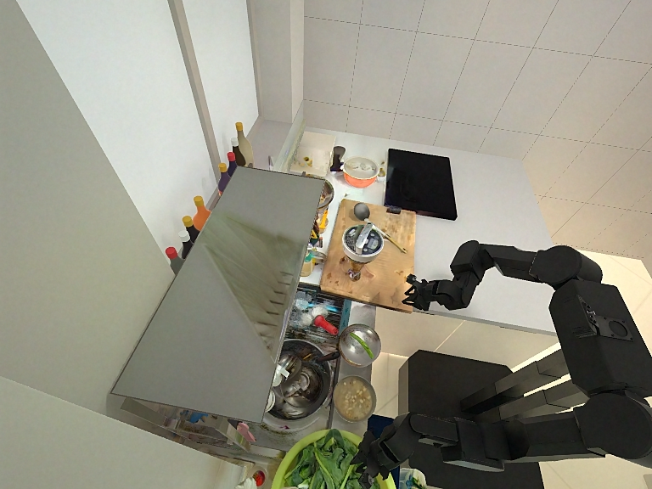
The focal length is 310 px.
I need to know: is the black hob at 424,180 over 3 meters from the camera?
No.
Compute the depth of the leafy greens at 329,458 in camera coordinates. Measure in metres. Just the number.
0.854
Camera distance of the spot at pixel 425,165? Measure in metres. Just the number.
1.901
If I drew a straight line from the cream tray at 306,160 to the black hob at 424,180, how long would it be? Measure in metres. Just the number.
0.713
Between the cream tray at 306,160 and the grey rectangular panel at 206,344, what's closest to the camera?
grey rectangular panel
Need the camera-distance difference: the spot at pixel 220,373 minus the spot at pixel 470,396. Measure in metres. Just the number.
-0.832
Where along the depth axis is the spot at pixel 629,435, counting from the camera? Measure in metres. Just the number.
0.602
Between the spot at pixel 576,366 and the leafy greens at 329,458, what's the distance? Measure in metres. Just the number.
0.672
